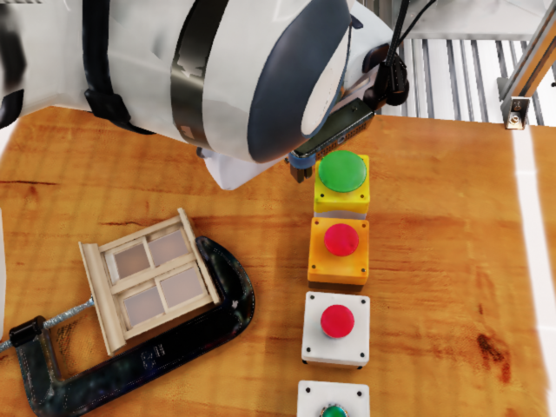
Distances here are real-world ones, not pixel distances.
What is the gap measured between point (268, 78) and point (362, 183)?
34.7 cm

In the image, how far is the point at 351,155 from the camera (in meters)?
0.558

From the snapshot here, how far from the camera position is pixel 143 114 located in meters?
0.247

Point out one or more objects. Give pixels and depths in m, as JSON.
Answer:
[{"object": "wooden window", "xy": [155, 278], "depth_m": 0.580}, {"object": "orange box", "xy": [339, 261], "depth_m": 0.520}]

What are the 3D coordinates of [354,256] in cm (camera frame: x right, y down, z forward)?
(9.1, 5.7, 52.1)

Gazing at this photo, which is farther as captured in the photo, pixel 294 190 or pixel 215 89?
pixel 294 190

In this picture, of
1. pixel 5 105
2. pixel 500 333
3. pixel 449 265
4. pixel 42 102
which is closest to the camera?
pixel 5 105

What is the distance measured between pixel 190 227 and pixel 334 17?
0.417 metres

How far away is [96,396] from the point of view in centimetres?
52.5

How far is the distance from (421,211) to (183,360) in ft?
1.212

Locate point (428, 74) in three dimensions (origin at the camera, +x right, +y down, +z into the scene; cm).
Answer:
(24.8, -22.1, 73.0)

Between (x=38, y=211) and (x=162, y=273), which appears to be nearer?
(x=162, y=273)

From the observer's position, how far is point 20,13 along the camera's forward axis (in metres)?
0.199

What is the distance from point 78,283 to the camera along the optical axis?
0.599 metres

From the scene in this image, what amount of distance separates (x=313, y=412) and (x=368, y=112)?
11.74 inches

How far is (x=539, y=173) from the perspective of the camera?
0.627 metres

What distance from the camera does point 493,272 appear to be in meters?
0.570

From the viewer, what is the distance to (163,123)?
0.815 ft
